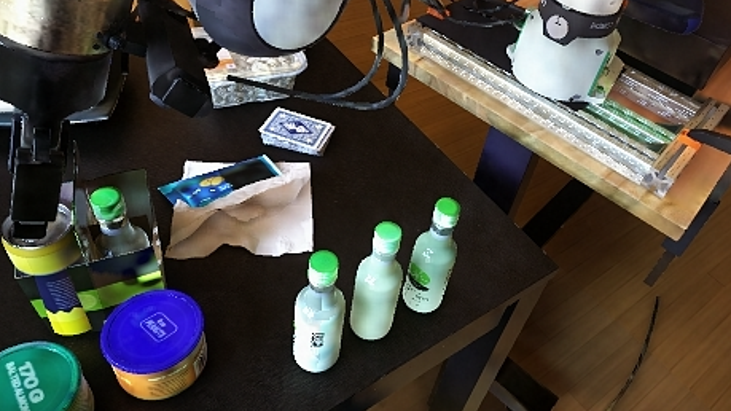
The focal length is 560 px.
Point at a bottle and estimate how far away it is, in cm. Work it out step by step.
Location: (419, 284)
Edge pixels: (411, 260), (451, 271)
Apparent size = √((451 − 411)² + (271 − 260)²) = 41 px
Physical size ≈ 4.6 cm
Distance = focal length × physical size / apparent size = 560 × 4.6 / 41 = 62.8 cm
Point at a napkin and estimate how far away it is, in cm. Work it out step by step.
Location: (277, 212)
Edge pixels: (173, 212), (311, 208)
Apparent size = √((311 − 173)² + (212 − 208)²) = 138 px
Physical size ≈ 16.9 cm
Distance = focal length × physical size / apparent size = 560 × 16.9 / 138 = 68.6 cm
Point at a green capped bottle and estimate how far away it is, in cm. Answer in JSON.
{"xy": [125, 236], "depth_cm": 52.6}
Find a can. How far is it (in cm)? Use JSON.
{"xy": [195, 365], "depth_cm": 54.2}
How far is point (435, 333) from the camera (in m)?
0.645
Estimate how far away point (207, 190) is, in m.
0.715
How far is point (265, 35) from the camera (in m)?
0.334
